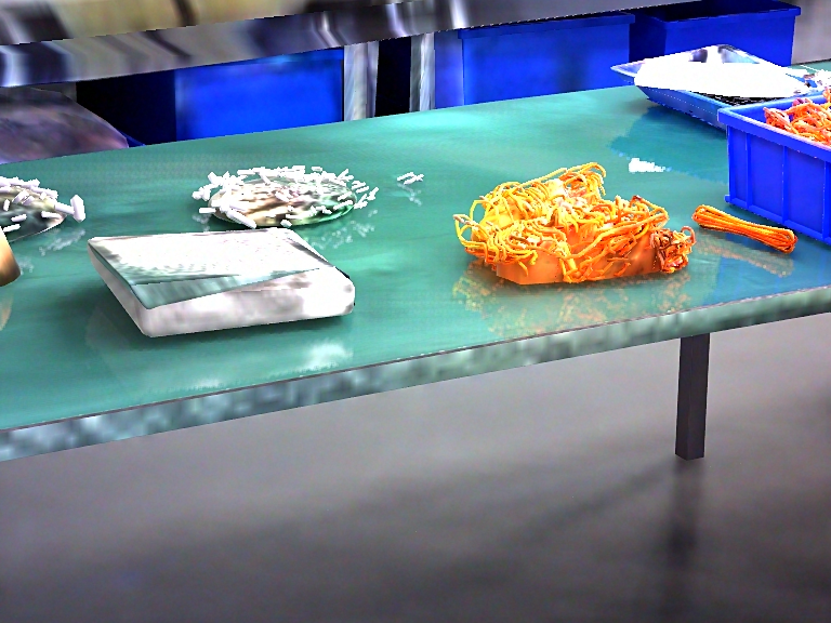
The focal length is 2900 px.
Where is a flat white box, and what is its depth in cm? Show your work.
Location: (280, 270)
Edge pixels: (109, 288), (347, 274)
Size in the image = √((347 − 109)² + (288 − 274)²) = 238 px
Actual size ≈ 31.9 cm
Depth = focal length × actual size / size in the image = 2900 × 31.9 / 238 = 388.7 cm
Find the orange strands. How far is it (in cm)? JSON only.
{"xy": [572, 210], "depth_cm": 408.3}
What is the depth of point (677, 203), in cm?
444.8
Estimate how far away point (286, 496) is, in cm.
517.0
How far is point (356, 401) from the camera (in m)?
5.65
